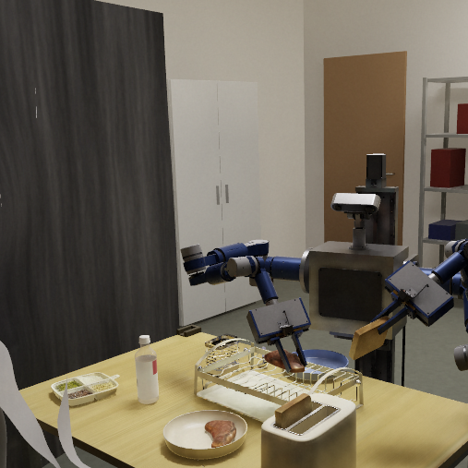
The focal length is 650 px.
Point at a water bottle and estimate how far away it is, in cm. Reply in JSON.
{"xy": [148, 372], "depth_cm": 186.1}
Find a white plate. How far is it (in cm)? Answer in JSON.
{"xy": [179, 439], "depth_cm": 166.4}
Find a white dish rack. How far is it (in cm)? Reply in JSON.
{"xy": [354, 378], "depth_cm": 184.3}
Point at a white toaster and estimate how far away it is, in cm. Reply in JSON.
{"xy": [303, 456], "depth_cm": 132.1}
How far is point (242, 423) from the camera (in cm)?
169.7
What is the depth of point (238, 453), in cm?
159.7
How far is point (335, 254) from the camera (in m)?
2.075
